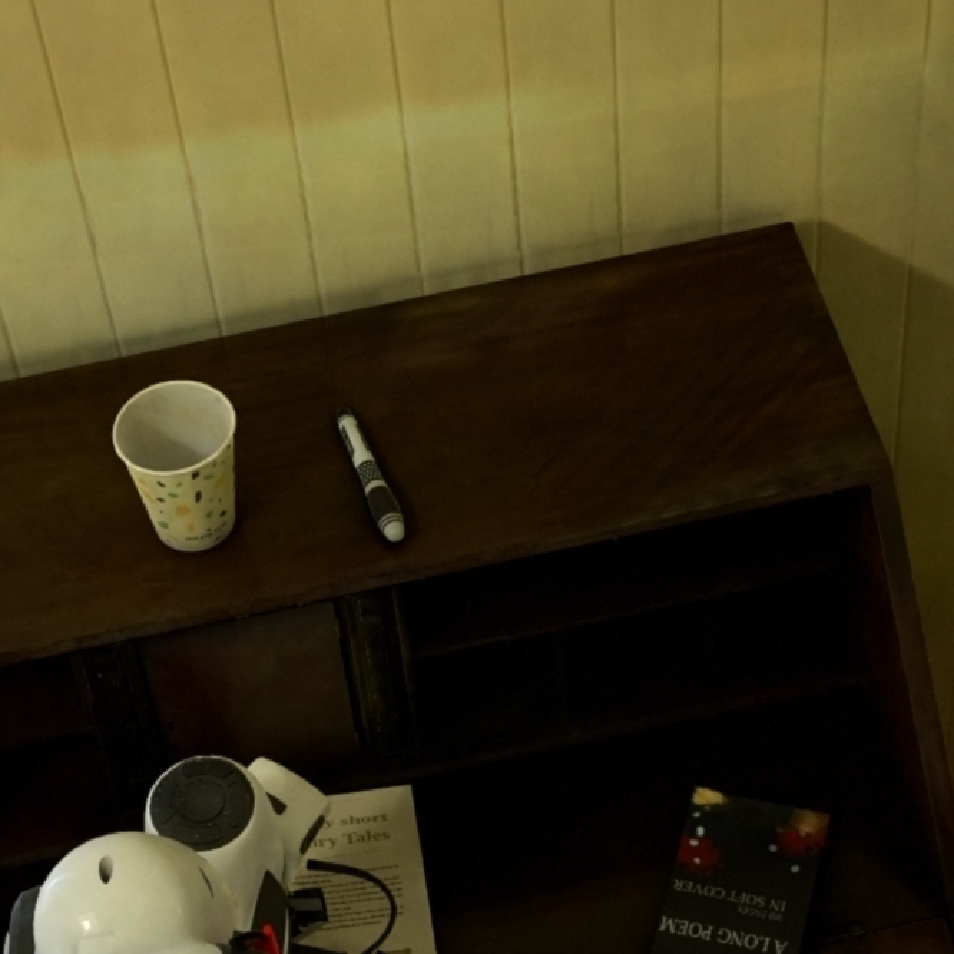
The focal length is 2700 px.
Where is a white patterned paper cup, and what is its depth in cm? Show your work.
Location: (199, 479)
Edges: (174, 381), (174, 548)
Span in the image = 548 − 381 = 167 px
Real span ≈ 12.8 cm
Depth = focal length × real span / span in the image = 2700 × 12.8 / 167 = 206.9 cm
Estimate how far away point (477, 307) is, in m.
2.158
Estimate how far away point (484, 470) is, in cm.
204.8
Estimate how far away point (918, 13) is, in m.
2.091
